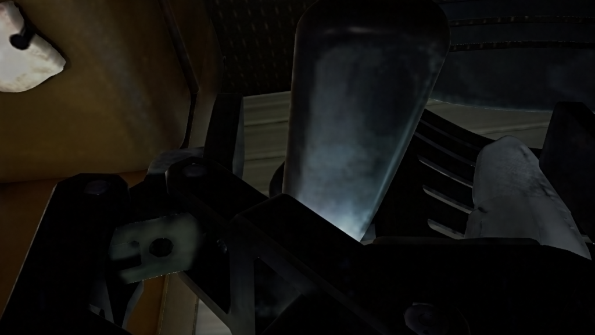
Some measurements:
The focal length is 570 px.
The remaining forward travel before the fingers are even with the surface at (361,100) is 3.6 centimetres.
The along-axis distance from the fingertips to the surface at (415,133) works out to 21.9 centimetres.
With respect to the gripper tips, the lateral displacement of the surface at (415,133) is 6.5 centimetres to the right.
